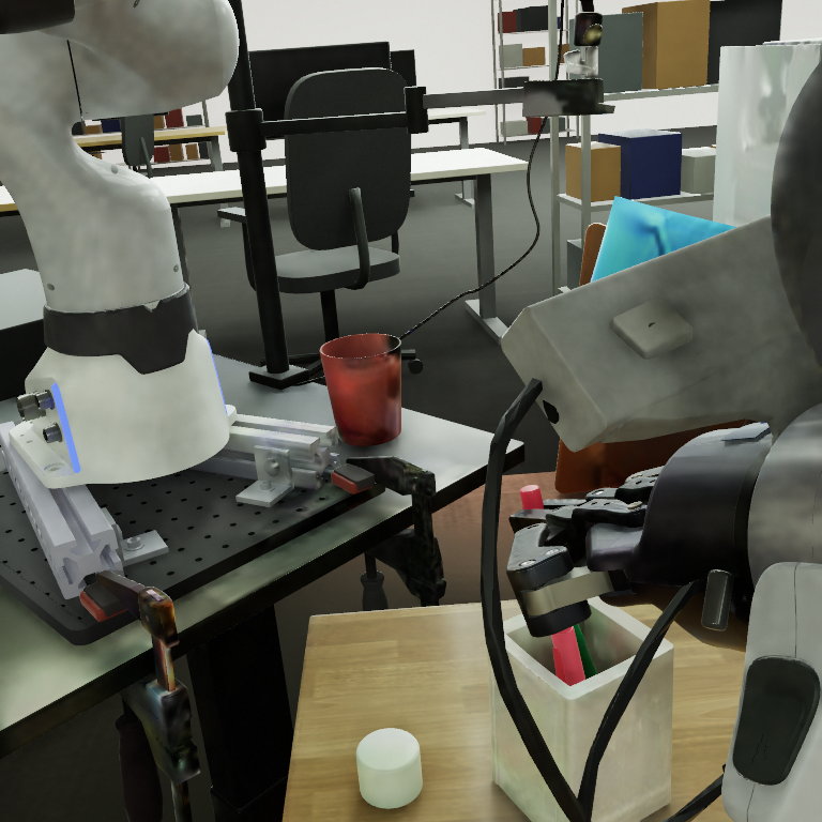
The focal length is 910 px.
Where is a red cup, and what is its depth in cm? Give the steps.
Pixel: (368, 379)
Opposite edges: (360, 333), (360, 446)
Apparent size = 446 - 333 = 113 px
True size ≈ 12.1 cm
Distance = focal length * true size / apparent size = 910 * 12.1 / 113 = 97.4 cm
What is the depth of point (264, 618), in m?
0.822
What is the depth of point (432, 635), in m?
0.628
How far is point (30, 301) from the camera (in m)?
1.261
